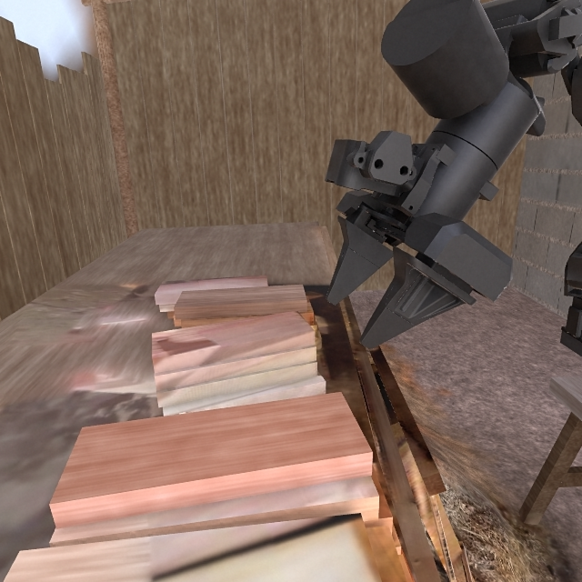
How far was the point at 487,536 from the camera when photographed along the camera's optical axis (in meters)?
1.024

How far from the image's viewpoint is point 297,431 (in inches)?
12.05

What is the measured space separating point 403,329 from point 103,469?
0.219m

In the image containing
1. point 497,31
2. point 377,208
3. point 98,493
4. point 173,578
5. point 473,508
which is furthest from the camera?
point 473,508

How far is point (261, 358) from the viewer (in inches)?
20.95

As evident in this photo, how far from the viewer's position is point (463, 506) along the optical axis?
42.49 inches

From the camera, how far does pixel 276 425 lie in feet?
1.029

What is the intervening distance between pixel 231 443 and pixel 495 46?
30.0 centimetres

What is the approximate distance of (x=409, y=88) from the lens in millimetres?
277

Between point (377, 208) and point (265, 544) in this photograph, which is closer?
point (265, 544)

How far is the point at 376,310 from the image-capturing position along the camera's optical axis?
30.1 centimetres

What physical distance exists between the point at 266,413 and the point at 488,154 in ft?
0.803

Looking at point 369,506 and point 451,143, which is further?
point 451,143

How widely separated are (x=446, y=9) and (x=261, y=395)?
417mm

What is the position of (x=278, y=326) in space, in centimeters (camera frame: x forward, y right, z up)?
(56.7, -1.6, -4.6)

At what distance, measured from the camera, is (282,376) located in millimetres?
544

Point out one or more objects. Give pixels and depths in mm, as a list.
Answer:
- reddish plank (129, 458): 287 mm

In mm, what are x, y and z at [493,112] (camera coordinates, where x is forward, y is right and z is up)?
(294, 137, 121)
